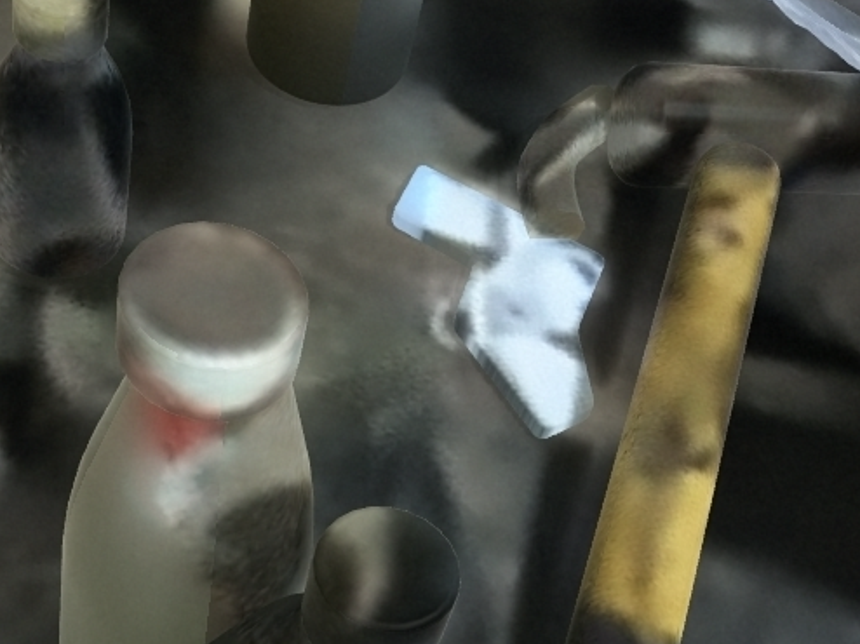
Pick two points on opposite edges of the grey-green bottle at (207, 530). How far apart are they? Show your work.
Actual size: about 4.6 cm
Endpoints: (66, 510), (313, 546)
Size in pixels = sqrt((313 - 66)^2 + (546 - 510)^2) = 250 px
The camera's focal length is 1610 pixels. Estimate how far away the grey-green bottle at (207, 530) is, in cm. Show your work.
Distance = focal length * actual size / size in pixels = 1610 * 4.6 / 250 = 29.6 cm
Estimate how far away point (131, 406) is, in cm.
26.9
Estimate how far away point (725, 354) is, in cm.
44.5
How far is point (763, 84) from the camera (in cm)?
50.3
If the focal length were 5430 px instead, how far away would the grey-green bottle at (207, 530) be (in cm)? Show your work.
Distance = focal length * actual size / size in pixels = 5430 * 4.6 / 250 = 99.9 cm
